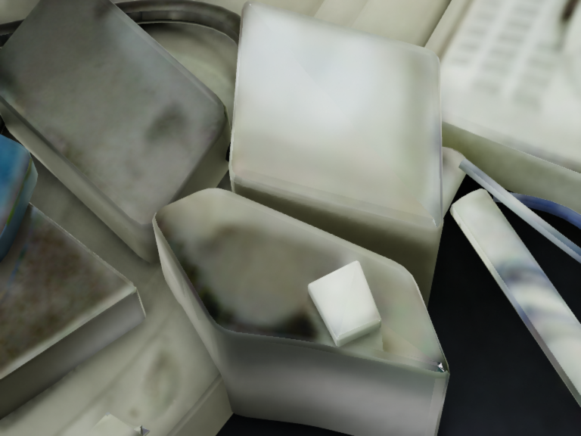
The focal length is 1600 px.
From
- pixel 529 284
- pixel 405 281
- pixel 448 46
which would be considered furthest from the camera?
pixel 448 46

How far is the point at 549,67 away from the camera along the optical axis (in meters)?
0.458

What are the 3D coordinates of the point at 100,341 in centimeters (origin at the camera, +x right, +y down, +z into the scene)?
(-5.2, 3.4, 43.7)

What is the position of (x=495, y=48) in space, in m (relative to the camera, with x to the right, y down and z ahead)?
(0.060, -0.050, 0.468)

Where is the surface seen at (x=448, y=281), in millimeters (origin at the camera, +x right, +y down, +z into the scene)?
(48, 19, 481)

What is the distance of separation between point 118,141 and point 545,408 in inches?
5.72

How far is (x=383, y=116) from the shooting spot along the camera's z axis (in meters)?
0.424

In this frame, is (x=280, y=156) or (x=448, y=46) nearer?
(x=280, y=156)

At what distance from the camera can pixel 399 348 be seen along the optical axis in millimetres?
398

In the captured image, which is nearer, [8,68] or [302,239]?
[302,239]

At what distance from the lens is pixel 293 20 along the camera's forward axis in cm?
43.8

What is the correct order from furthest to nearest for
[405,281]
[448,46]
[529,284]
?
[448,46]
[529,284]
[405,281]

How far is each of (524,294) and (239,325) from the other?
3.25 inches

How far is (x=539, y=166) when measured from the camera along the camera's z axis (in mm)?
447

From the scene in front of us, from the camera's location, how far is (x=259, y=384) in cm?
43.5

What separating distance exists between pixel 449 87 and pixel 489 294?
0.064 meters

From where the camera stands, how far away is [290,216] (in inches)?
17.00

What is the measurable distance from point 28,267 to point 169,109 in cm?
5.9

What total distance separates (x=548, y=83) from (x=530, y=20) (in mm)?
25

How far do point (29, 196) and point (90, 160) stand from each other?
20 millimetres

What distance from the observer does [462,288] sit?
0.480 m

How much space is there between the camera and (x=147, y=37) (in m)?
0.456

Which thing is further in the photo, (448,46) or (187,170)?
(448,46)
